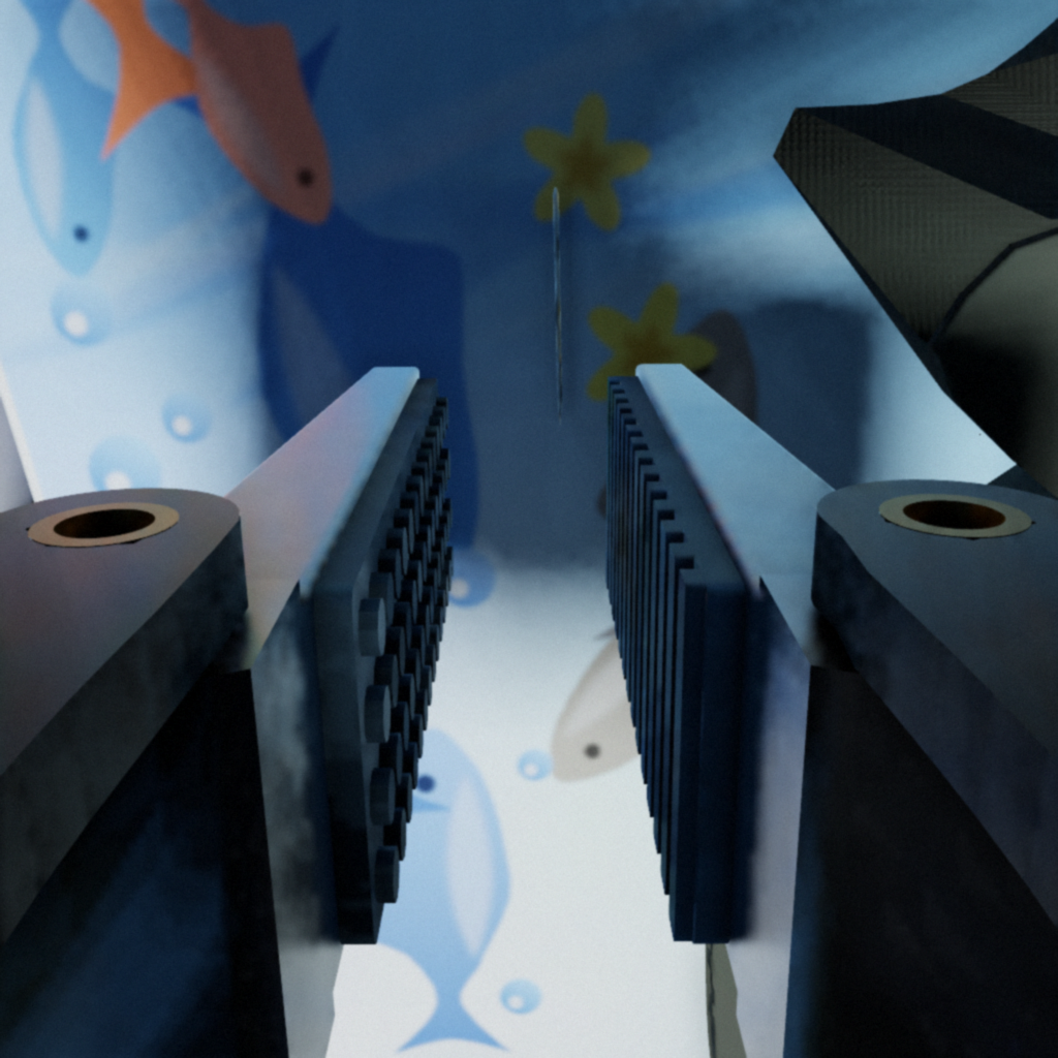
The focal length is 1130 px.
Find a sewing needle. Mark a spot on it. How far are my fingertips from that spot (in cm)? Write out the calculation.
Where the fingertips would meet: pixel (528, 487), depth ≈ 11.5 cm
Sewing needle: pixel (554, 212), depth ≈ 16.8 cm
Ahead = object depth - fingertip depth = 16.8 - 11.5 = 5.3 cm
Right of the fingertips ≈ 0.4 cm
Down from the fingertips ≈ -4.3 cm
Straight-line distance = sqrt(ahead^2 + right^2 + down^2) = sqrt(5.3^2 + 0.4^2 + (-4.3)^2) = 6.8 cm
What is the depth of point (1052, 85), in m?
0.136
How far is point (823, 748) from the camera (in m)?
0.045
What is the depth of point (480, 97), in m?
0.165
